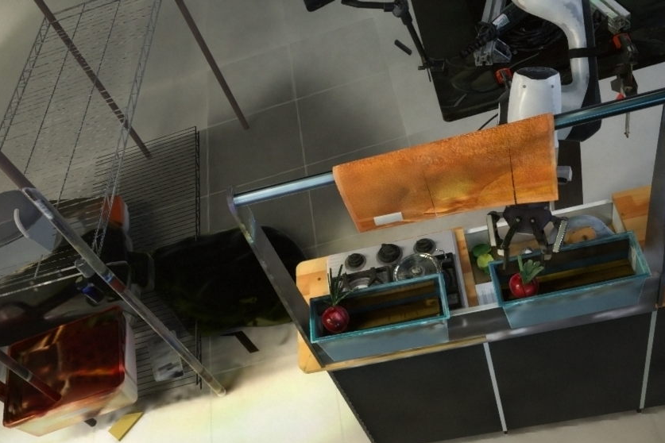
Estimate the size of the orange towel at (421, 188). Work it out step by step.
Actual size ≈ 32.6 cm
Endpoints: (347, 207), (555, 155)
Size in the image = √((555 − 347)² + (207 − 155)²) = 214 px
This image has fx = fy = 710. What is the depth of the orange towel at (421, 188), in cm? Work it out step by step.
Depth = focal length × actual size / size in the image = 710 × 32.6 / 214 = 108.2 cm
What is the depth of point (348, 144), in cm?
271.2
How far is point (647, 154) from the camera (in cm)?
228.6
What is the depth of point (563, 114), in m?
1.03
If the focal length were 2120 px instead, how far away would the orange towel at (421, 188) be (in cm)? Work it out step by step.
Depth = focal length × actual size / size in the image = 2120 × 32.6 / 214 = 323.0 cm
